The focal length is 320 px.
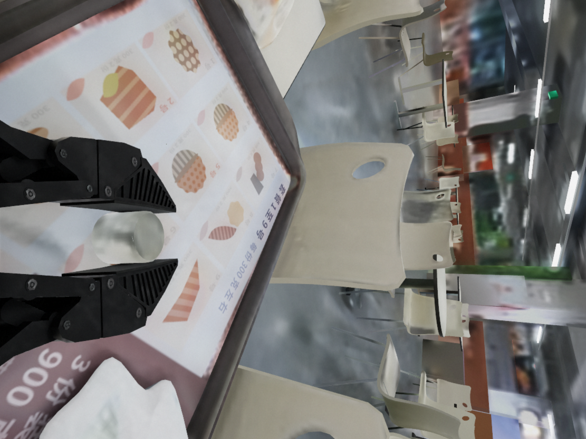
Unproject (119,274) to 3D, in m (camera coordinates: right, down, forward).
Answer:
(-0.076, 0.024, 0.137)

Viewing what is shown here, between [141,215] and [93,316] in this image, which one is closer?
[93,316]

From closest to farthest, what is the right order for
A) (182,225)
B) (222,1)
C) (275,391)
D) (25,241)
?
(25,241) → (182,225) → (222,1) → (275,391)

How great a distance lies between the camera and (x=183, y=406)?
26.1cm

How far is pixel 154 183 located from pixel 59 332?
91mm

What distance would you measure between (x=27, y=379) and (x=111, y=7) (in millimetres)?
249

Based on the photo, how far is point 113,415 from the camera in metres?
0.19

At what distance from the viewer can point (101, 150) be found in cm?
12.8

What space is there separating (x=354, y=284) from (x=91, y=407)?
15.73 inches

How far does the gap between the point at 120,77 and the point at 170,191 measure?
0.09 m

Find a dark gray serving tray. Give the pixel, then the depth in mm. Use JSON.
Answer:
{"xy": [35, 22], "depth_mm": 186}

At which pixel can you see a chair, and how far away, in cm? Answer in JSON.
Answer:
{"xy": [347, 9], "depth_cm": 128.9}

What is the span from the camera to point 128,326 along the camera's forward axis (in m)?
0.14

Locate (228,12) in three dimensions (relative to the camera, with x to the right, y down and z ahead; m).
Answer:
(-0.066, -0.212, 0.323)

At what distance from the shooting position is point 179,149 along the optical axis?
0.27 meters

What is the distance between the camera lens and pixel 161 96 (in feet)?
0.85

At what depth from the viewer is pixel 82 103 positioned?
0.672 ft

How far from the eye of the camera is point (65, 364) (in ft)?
0.61

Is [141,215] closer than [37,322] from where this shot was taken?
No
